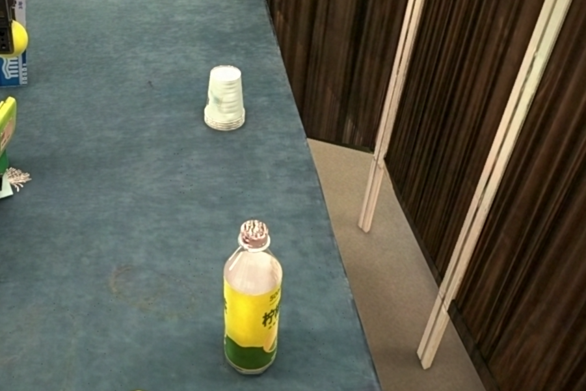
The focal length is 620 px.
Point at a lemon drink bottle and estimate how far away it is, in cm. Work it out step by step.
Position in the image: (251, 286)
Edges: (224, 303), (279, 303)
Apparent size = 279 − 224 = 55 px
Real size ≈ 5.9 cm
Depth = focal length × real size ÷ apparent size = 620 × 5.9 ÷ 55 = 66.5 cm
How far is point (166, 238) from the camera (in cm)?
88.3
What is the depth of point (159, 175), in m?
0.991
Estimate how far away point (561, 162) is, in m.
0.991
